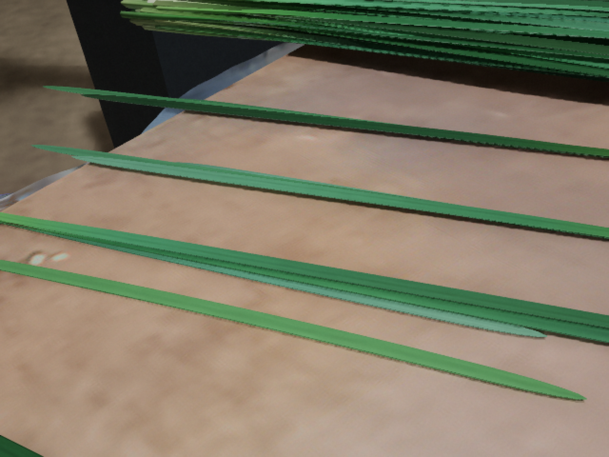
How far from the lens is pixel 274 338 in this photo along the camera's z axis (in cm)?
23.0

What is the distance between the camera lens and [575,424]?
0.198 m

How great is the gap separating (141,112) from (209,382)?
1.623 ft

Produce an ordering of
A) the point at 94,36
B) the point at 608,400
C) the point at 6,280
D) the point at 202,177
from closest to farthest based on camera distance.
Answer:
1. the point at 608,400
2. the point at 6,280
3. the point at 202,177
4. the point at 94,36

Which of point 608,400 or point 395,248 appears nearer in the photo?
point 608,400

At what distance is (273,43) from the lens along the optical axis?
67.3cm

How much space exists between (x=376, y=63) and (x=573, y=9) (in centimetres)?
8.7

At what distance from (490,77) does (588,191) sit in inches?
3.27

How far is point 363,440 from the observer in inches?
7.90

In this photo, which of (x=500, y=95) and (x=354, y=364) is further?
(x=500, y=95)

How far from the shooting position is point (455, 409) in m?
0.205

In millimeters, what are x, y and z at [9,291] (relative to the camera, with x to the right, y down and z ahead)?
(-100, 21, 257)

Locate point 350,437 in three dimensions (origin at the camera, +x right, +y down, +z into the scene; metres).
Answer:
(0.012, 0.056, 0.202)

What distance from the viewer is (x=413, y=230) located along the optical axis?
260 millimetres

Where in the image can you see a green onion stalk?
(207,169)

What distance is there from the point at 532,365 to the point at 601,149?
0.342ft

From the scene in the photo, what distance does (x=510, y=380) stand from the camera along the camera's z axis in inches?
8.20

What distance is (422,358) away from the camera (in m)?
0.217
